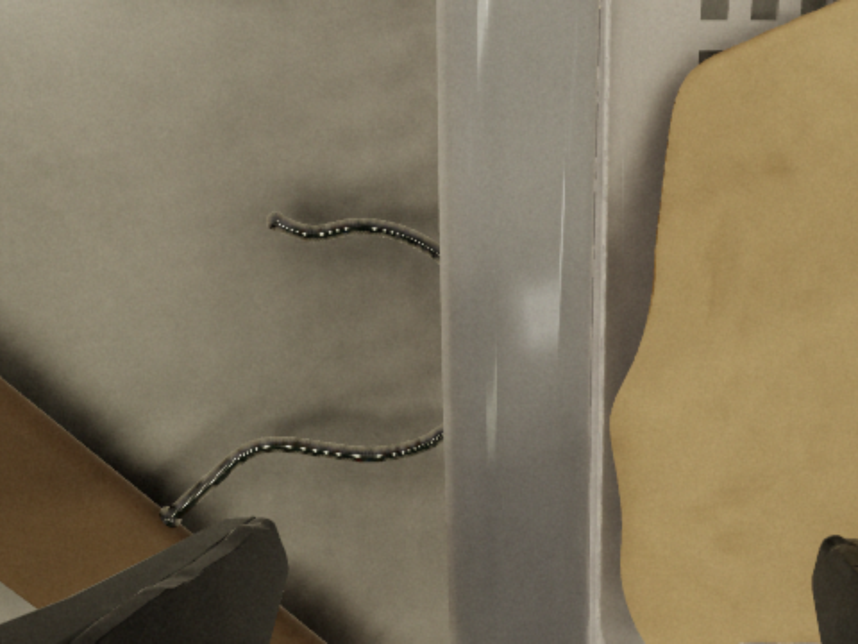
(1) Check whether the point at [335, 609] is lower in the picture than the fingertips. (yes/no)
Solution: Yes.
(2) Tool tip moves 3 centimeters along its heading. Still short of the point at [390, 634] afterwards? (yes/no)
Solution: Yes.
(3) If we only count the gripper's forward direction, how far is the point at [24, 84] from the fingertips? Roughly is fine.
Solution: 9 centimeters in the pointing direction.
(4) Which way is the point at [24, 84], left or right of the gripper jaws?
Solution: That's left.
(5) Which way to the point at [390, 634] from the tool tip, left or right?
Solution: Hmm, left.
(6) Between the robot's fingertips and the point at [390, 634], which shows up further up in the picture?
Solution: The robot's fingertips are further up in the picture.
